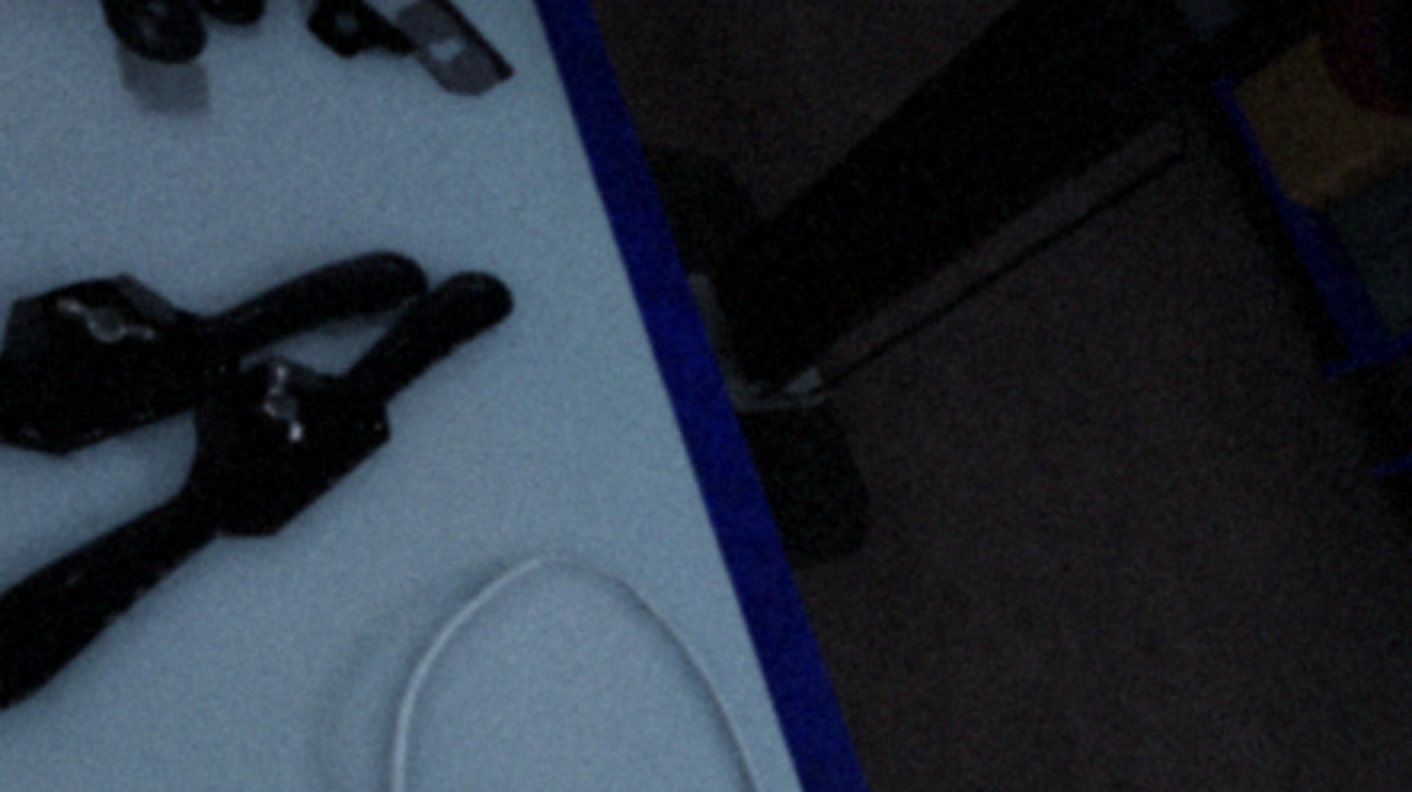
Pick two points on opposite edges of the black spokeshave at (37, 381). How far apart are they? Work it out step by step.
Real span ≈ 4.2 cm
Edge pixels: (12, 306), (62, 456)
Span in pixels = √((62 − 12)² + (456 − 306)²) = 158 px
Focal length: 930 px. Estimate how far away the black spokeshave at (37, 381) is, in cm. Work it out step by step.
Distance from the camera = focal length × real span / span in pixels = 930 × 4.2 / 158 = 24.7 cm
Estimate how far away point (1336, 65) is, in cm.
25.7
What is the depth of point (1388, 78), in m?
0.24
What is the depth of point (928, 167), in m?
0.83
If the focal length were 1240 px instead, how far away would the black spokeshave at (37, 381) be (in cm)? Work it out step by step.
Distance from the camera = focal length × real span / span in pixels = 1240 × 4.2 / 158 = 33.0 cm
